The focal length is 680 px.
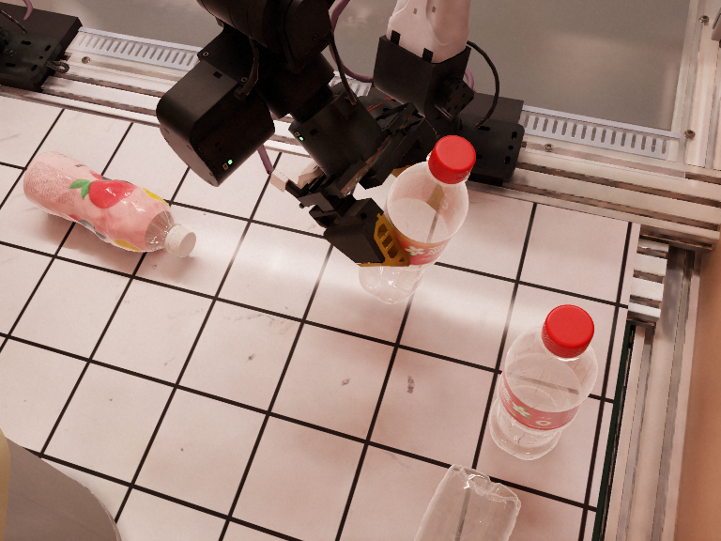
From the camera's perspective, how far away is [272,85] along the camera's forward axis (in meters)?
0.482

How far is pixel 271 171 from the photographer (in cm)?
59.6

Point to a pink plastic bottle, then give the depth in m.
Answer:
(81, 195), 0.718 m

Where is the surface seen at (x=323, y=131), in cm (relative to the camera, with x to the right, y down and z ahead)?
(-2.7, -10.2, 49.6)

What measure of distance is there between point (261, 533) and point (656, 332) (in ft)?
1.465

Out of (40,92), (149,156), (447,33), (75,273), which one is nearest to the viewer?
(447,33)

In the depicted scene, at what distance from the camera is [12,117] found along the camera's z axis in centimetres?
86.6

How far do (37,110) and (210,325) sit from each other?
0.405 metres

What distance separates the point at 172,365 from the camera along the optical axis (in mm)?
685

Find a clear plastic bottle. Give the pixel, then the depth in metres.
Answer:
(423,220), 0.497 metres

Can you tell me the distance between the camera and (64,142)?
83.9 centimetres

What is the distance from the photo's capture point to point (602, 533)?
641 millimetres

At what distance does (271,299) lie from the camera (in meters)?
0.711

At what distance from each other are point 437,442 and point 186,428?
0.241 m

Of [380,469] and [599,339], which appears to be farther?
[599,339]

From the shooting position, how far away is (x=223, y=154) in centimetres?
46.4

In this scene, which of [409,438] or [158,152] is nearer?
[409,438]

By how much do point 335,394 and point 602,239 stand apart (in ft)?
1.055

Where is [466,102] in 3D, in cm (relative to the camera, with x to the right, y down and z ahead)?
(10.7, -17.0, 68.8)
